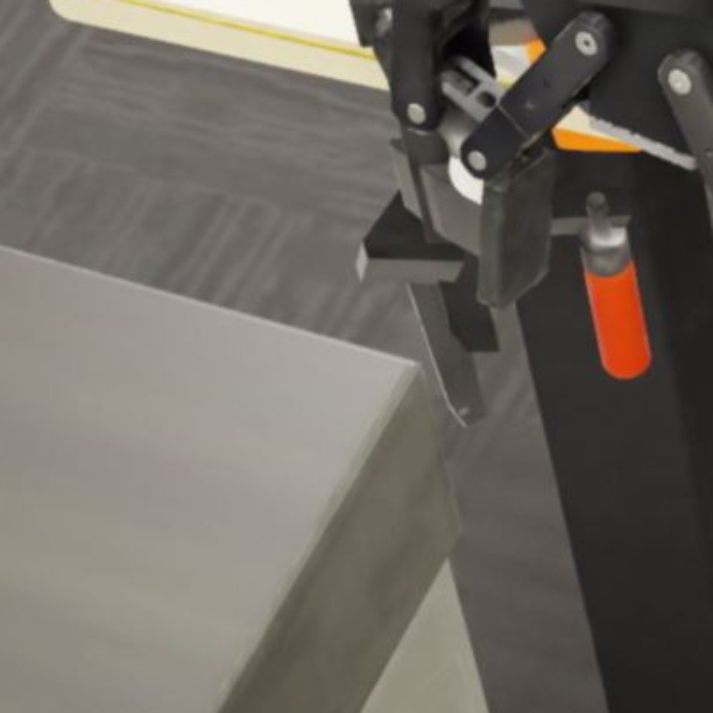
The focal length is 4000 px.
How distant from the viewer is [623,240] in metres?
1.592

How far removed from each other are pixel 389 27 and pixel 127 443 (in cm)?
100.9

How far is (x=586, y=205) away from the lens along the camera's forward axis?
1.580 metres

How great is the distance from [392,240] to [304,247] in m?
1.119

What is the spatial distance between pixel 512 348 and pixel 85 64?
1.432ft

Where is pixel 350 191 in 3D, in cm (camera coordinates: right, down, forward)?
(-0.4, -11.4, 276.5)

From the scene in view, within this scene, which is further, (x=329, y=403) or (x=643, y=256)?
(x=643, y=256)

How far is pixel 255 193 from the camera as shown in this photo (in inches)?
109.46

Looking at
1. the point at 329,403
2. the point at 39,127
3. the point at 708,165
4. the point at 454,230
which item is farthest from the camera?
the point at 39,127

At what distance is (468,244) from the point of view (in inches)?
62.80

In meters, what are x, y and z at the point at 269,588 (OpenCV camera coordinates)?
(-0.011, 0.029, 0.497)

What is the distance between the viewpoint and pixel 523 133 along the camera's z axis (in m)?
0.948

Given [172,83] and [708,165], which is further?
[172,83]

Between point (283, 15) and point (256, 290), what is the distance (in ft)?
3.777

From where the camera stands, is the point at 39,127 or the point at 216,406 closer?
the point at 216,406

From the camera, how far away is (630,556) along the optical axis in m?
1.858

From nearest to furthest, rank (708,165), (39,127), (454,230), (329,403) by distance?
(329,403)
(708,165)
(454,230)
(39,127)

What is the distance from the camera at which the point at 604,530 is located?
72.87 inches

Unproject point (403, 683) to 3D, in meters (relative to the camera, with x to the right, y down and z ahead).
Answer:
(0.006, 0.044, 0.541)

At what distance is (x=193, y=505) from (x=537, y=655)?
1.991 metres

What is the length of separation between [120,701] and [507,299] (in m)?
0.511

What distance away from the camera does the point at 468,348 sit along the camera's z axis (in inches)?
65.64

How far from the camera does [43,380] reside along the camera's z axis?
52.5cm
